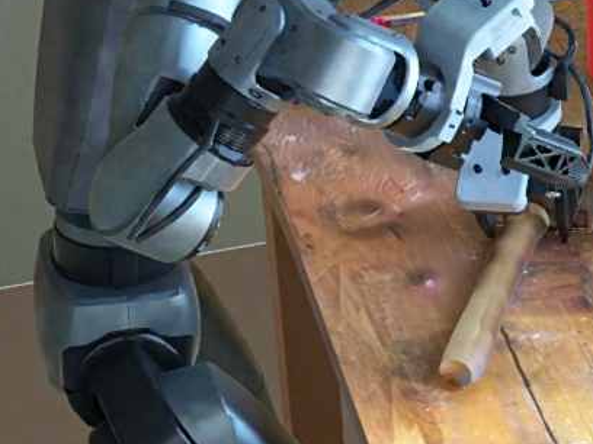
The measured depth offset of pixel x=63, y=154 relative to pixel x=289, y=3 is 0.3 m.
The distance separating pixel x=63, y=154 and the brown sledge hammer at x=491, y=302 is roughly 0.3 m.
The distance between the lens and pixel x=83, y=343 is 1.9 m.
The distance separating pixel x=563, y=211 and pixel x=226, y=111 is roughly 0.4 m.
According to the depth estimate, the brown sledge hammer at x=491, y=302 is 1.9 m from the camera.
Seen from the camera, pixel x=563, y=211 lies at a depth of 1.9 m.
